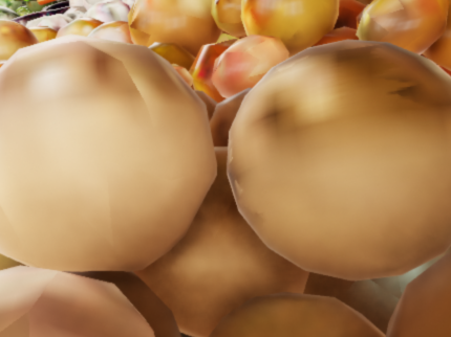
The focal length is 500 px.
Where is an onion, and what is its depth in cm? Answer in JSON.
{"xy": [408, 134], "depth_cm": 8.9}
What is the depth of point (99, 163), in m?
0.094
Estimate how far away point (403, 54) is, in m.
0.101
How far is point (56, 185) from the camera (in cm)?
9.3
